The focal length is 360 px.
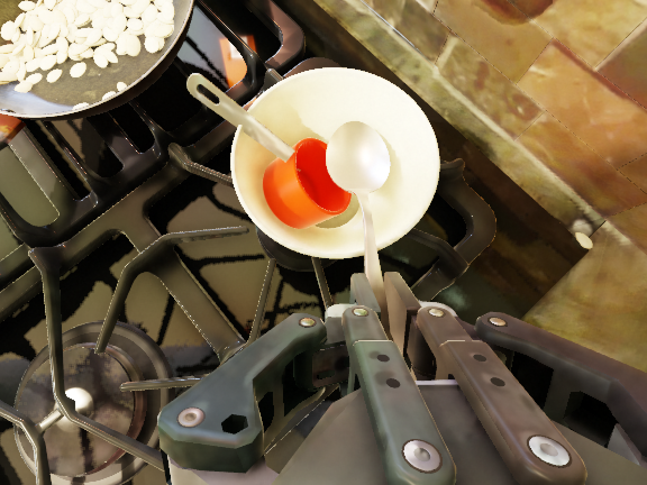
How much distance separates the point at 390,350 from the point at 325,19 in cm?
37.3

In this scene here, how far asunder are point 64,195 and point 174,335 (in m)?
0.149

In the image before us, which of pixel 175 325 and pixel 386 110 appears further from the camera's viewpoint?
pixel 175 325

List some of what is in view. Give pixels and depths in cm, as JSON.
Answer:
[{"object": "metal spoon", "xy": [358, 159], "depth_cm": 23.2}, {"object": "red measuring cup", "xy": [310, 186], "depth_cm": 25.9}]

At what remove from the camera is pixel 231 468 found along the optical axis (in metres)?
0.074

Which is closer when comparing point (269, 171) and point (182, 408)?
point (182, 408)

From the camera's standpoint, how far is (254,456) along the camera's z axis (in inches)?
2.97

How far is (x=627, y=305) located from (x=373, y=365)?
329 millimetres

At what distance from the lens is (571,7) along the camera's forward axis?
243mm

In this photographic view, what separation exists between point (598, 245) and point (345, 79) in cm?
26.9

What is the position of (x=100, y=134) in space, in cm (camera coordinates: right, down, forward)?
(-19.6, -9.5, 29.6)

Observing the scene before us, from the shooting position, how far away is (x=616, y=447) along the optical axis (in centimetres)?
9.1

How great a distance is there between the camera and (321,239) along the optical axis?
23.7 cm

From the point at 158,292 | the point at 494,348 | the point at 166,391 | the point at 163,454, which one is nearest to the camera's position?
the point at 163,454

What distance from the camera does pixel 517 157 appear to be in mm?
345

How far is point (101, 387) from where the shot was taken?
9.87 inches

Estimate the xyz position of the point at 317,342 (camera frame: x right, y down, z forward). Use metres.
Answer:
(-0.003, 0.032, 0.112)

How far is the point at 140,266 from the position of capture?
25.2 cm
